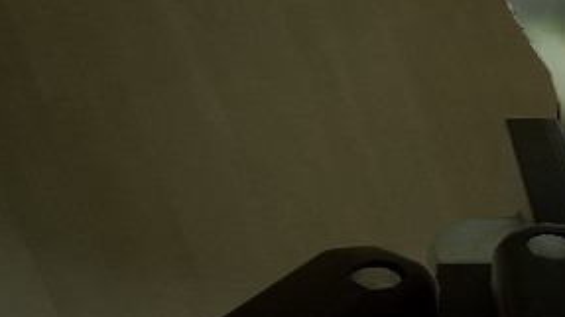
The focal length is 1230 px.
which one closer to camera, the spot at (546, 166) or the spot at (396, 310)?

spot at (396, 310)

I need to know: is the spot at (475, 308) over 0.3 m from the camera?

no

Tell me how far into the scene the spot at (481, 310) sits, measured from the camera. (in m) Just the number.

0.123

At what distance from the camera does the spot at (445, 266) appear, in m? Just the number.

0.132

